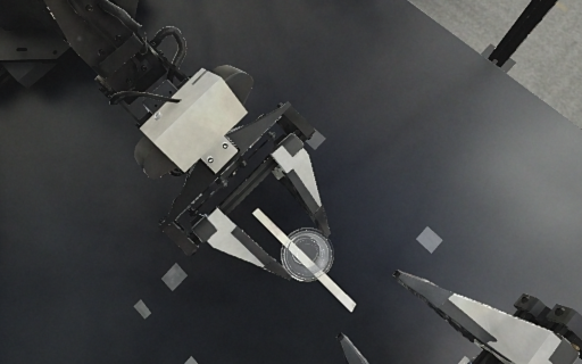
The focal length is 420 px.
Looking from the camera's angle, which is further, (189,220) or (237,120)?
(189,220)

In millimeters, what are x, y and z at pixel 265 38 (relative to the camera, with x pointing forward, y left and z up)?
(524, 32, 179)

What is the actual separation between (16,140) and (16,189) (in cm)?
6.1

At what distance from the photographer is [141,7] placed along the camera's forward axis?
1.784ft

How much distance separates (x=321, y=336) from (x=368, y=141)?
219 mm

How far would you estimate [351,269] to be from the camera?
0.448 metres

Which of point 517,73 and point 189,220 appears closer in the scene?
point 189,220

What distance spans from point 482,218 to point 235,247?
10.90 inches

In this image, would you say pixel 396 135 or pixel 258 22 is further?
pixel 258 22

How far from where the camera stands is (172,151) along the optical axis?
0.836 feet

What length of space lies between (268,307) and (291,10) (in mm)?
361

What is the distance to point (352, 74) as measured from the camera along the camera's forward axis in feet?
1.661

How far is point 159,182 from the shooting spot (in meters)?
0.482

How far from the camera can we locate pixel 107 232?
470mm

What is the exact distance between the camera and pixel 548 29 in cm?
133.8

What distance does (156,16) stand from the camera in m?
0.539

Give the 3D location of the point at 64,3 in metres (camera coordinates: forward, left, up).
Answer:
(0.280, 0.151, 0.118)
